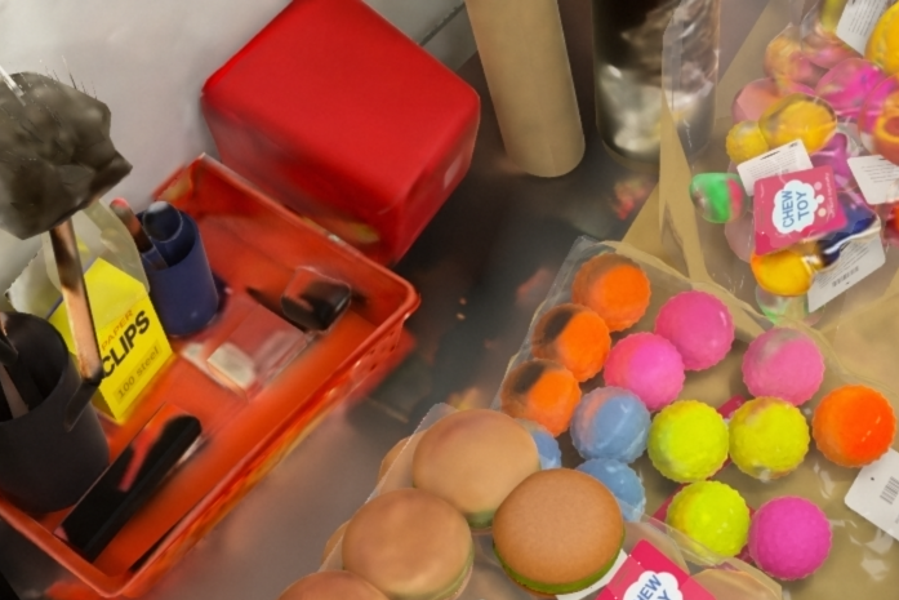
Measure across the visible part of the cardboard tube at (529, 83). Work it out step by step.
Real span ≈ 6.9 cm
Endpoints: (490, 93), (571, 73)
Apparent span = √((571 − 490)² + (93 − 73)²) = 83 px
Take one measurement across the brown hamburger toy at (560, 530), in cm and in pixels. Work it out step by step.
Real span ≈ 9.0 cm
Endpoints: (511, 580), (605, 486)
Apparent span = √((605 − 511)² + (580 − 486)²) = 133 px
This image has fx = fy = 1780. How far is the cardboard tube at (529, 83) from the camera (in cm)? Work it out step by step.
Distance from the camera = focal length × real span ÷ apparent span = 1780 × 6.9 ÷ 83 = 148.0 cm
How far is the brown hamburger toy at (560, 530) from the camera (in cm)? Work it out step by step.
Distance from the camera = focal length × real span ÷ apparent span = 1780 × 9.0 ÷ 133 = 120.5 cm
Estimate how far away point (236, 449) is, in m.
1.39
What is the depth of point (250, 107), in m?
1.41
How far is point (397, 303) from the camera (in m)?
1.40
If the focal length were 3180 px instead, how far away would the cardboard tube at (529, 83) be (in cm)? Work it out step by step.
Distance from the camera = focal length × real span ÷ apparent span = 3180 × 6.9 ÷ 83 = 264.4 cm
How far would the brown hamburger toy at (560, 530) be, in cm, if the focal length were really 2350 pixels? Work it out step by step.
Distance from the camera = focal length × real span ÷ apparent span = 2350 × 9.0 ÷ 133 = 159.0 cm
